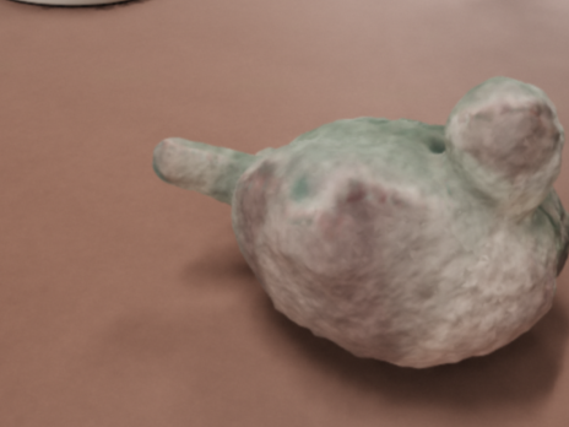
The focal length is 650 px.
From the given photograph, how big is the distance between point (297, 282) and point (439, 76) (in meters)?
0.275

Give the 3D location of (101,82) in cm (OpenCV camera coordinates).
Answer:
(-10.0, -7.1, 35.6)

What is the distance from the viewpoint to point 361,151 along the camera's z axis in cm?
16.4

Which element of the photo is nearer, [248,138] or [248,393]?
[248,393]

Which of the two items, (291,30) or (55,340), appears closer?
(55,340)

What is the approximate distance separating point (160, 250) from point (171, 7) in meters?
0.326

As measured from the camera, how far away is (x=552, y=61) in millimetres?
439

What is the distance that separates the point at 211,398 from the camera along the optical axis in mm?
169

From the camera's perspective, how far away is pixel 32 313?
194mm

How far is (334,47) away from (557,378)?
30.5 cm

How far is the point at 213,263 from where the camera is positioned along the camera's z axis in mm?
220

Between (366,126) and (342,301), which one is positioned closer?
(342,301)

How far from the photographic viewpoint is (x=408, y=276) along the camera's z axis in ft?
0.486

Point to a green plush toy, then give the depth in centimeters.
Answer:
(355, 223), 15.1 centimeters

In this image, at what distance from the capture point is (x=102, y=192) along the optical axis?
256mm

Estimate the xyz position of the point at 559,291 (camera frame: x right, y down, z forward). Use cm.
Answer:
(9.3, 2.6, 21.6)

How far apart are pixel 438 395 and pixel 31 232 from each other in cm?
14.8

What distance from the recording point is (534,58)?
44.4cm
